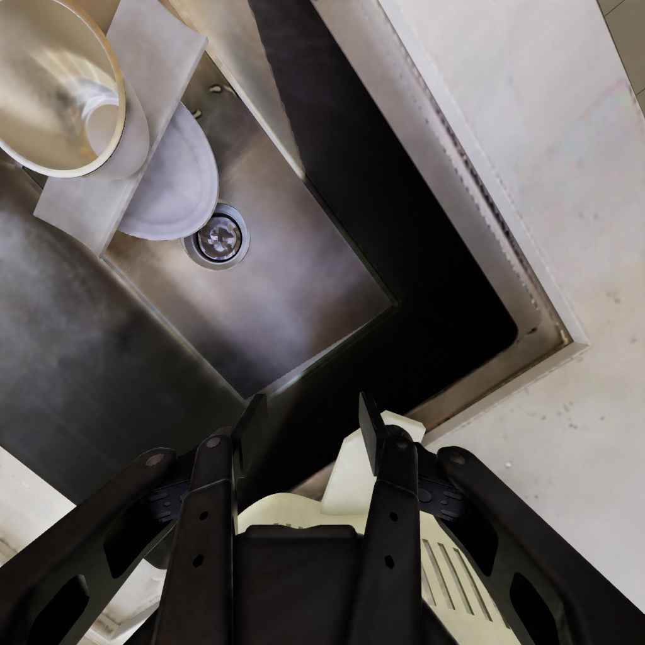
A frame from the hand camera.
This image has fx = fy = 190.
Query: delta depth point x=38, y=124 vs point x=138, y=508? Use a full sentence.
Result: The range offset of point x=38, y=124 beyond point x=138, y=508 is 0.150 m.
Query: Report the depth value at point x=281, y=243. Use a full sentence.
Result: The estimated depth of point x=281, y=243 from the camera is 0.318 m.
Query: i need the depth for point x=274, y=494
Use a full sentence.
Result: Along the camera's viewing axis, point x=274, y=494 is 0.148 m out.
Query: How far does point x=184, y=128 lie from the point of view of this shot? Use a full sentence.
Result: In this image, the depth of point x=184, y=128 is roughly 0.265 m.
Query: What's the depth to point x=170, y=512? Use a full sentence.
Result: From where the picture was taken, point x=170, y=512 is about 0.069 m away.
